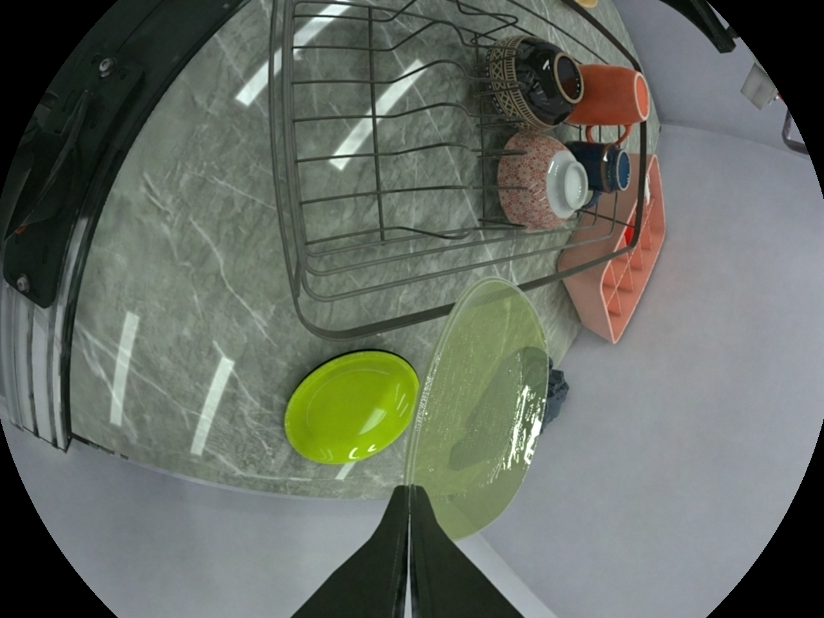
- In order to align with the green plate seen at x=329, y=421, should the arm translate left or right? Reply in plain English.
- Going by the photo, left.
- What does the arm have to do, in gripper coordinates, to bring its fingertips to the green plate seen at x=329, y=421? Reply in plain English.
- It's 86 millimetres left, 30 millimetres down and 190 millimetres forward.
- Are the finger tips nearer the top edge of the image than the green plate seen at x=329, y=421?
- No.
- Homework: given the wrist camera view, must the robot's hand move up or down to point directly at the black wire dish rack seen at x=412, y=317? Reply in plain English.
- Should be up.
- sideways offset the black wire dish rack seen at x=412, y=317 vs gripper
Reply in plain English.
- 2 millimetres right, roughly.
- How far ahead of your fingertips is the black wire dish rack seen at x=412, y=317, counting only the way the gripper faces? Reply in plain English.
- 60 millimetres along the approach axis.
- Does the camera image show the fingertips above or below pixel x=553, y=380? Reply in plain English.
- The fingertips appear below pixel x=553, y=380 in the camera image.
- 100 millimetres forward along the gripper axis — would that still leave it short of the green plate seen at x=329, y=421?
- Yes.
